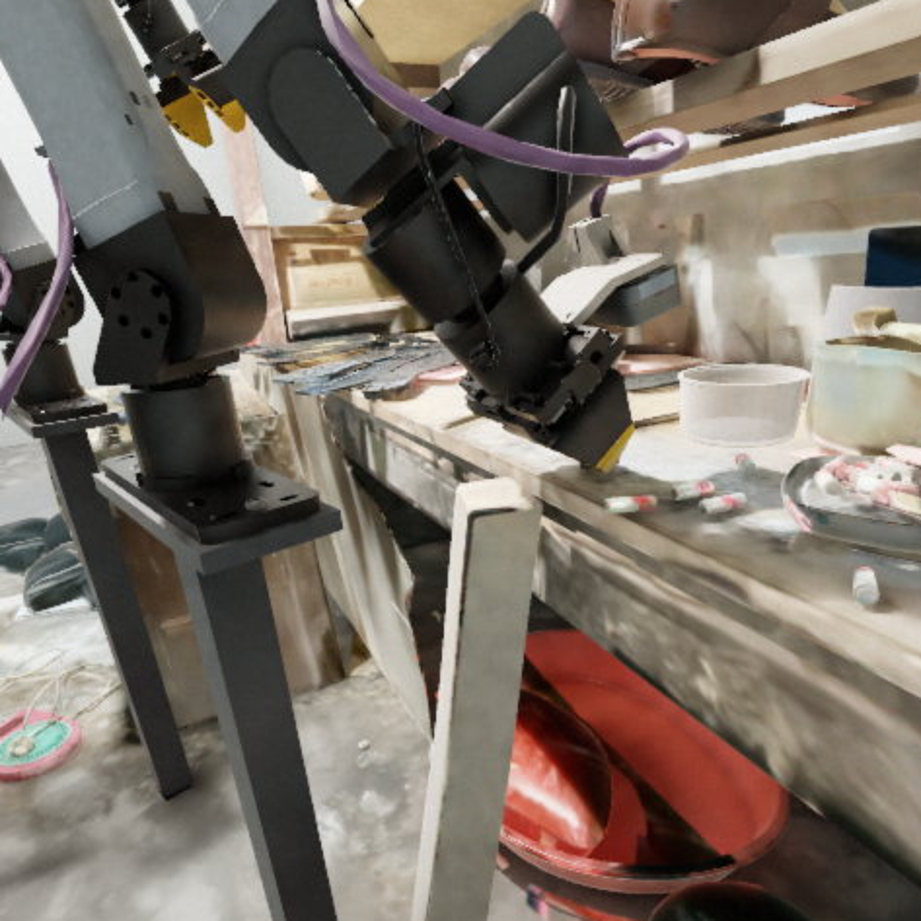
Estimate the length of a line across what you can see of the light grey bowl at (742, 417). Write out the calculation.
Actual size ≈ 8.2 cm
Edges: (680, 405), (801, 405)
Apparent size = 801 − 680 = 121 px
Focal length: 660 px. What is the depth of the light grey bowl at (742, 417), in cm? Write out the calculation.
Distance from the camera = focal length × actual size / apparent size = 660 × 8.2 / 121 = 44.7 cm
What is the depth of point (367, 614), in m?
1.126
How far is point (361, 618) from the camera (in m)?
1.197
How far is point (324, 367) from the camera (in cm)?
86.5
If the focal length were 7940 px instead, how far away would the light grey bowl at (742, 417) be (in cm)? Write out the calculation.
Distance from the camera = focal length × actual size / apparent size = 7940 × 8.2 / 121 = 538.1 cm
